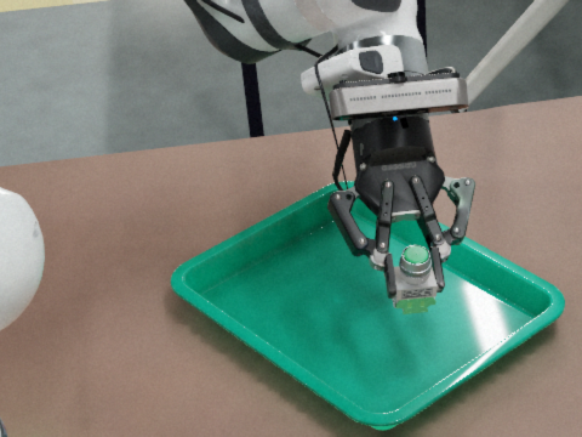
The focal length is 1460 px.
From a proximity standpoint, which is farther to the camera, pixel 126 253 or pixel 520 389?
pixel 126 253

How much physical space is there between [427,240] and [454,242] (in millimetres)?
25

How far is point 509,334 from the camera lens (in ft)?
4.638

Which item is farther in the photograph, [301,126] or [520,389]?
[301,126]

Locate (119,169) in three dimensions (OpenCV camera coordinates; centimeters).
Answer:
(-20.2, -5.8, 172.9)

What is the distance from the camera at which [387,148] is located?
132.8 cm

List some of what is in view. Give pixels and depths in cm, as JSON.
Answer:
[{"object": "push button", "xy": [409, 278], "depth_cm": 130.3}]

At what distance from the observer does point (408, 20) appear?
137.4cm

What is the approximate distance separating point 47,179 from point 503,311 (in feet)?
1.923

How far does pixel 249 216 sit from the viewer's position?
162.5cm

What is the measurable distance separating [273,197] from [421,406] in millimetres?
425

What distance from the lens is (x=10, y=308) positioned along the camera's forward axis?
969mm

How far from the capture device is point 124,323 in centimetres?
148.4

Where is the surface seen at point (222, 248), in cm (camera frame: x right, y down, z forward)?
(-7.1, 3.1, 152.4)

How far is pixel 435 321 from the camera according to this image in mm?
1440

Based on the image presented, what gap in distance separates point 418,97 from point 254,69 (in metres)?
1.706

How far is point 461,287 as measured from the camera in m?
1.482

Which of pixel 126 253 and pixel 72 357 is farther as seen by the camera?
pixel 126 253
